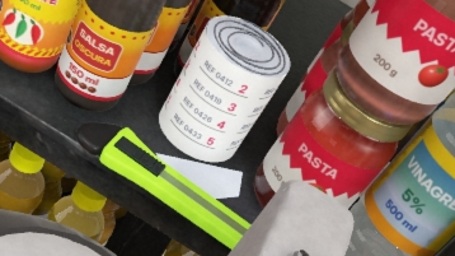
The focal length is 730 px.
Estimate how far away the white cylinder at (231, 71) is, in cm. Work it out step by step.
Actual size ≈ 9.3 cm
Opposite edges: (180, 150), (260, 28)
Size in pixels = √((260 - 180)² + (150 - 28)²) = 146 px
Depth = focal length · actual size / size in pixels = 730 · 9.3 / 146 = 46.5 cm
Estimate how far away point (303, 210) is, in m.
0.32
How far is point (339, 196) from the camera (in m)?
0.44
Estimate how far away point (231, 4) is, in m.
0.47
